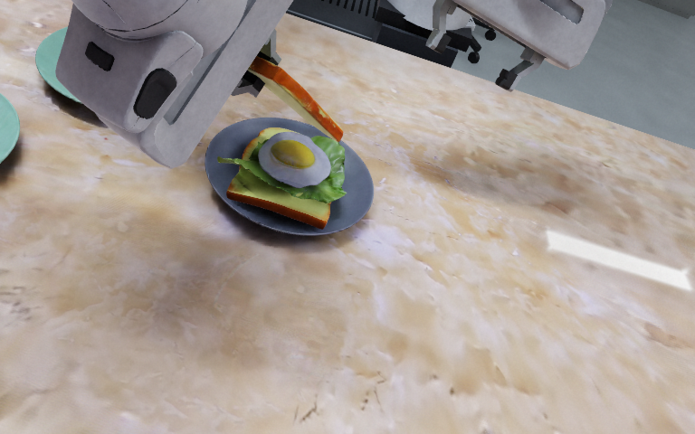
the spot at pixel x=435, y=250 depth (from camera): 0.584 m
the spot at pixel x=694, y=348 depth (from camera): 0.597 m
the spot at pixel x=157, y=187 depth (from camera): 0.530 m
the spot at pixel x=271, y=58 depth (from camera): 0.438 m
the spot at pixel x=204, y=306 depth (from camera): 0.454 m
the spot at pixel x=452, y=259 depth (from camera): 0.581 m
